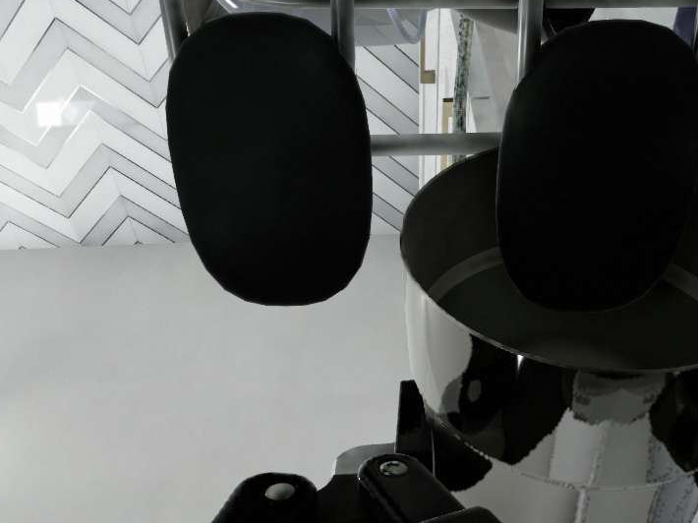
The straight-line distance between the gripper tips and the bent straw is 308 millimetres.
